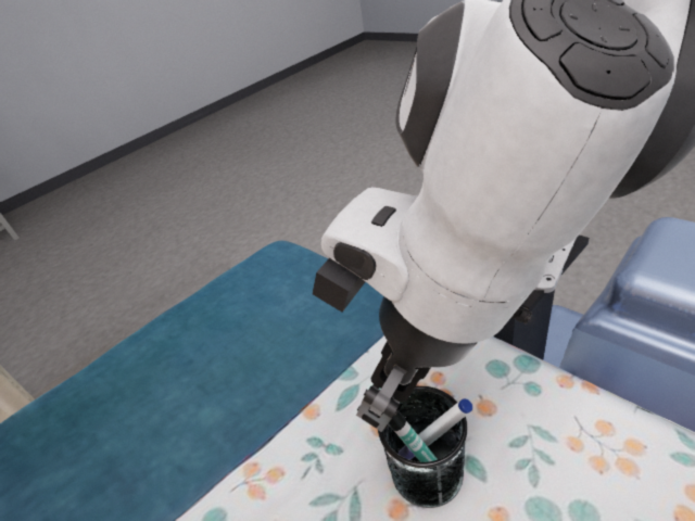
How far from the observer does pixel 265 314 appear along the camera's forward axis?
0.77m

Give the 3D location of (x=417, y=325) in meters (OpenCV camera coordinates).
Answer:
(0.043, 0.040, 0.280)

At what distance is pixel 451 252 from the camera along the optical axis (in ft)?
0.77

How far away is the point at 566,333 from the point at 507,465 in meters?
0.82

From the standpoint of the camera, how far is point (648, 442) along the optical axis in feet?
1.66

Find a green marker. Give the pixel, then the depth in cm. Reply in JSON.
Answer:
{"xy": [417, 444], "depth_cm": 47.5}

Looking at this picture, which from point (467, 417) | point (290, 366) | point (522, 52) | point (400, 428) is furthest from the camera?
point (290, 366)

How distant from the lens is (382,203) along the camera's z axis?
1.019 ft

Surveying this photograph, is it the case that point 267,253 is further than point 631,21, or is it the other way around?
point 267,253

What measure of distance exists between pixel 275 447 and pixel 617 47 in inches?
21.68

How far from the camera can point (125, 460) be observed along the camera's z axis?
0.60 metres

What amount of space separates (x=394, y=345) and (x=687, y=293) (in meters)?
0.53

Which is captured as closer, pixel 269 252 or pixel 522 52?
pixel 522 52

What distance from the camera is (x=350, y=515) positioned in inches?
19.66

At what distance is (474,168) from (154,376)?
656 mm

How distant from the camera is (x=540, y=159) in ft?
0.59

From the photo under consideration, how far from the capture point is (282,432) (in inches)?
23.29

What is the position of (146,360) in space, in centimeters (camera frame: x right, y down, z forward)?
(-32.5, 16.2, 73.3)
